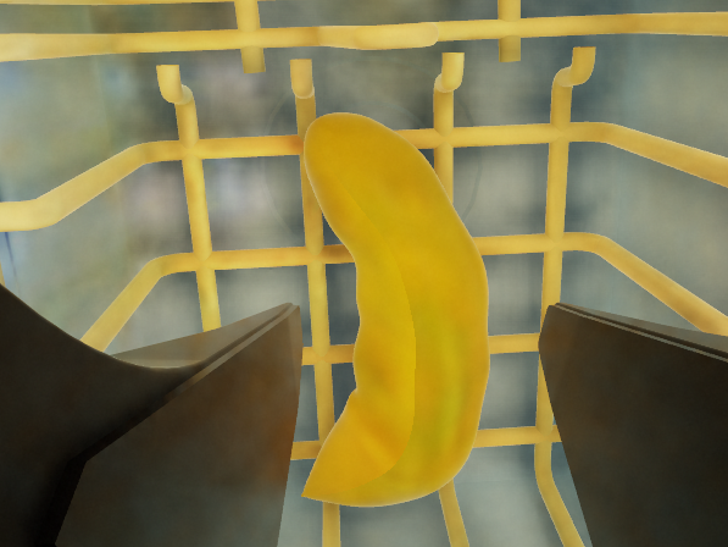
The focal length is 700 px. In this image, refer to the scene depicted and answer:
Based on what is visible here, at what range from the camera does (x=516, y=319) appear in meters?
0.171

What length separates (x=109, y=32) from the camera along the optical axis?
0.471ft

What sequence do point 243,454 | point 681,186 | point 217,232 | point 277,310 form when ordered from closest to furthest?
point 243,454, point 277,310, point 681,186, point 217,232

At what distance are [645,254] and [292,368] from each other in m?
0.082

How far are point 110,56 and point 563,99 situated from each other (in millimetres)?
94

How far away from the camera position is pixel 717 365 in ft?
0.224

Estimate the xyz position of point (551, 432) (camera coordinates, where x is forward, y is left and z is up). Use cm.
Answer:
(17.3, -4.6, -3.9)

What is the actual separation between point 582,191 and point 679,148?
0.043m

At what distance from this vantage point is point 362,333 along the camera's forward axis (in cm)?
14.2

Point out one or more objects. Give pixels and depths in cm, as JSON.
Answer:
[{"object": "yellow banana", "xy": [398, 452], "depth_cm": 14.2}]

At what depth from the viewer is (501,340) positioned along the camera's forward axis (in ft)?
0.537

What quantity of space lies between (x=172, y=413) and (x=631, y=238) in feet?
0.416

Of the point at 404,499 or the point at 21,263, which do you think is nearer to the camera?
the point at 21,263

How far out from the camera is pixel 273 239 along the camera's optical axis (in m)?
0.161

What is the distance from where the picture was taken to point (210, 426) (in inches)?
2.47

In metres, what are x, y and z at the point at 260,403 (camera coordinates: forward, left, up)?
(0.086, 0.013, -0.016)

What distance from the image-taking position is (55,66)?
125 mm

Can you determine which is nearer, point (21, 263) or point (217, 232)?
point (21, 263)
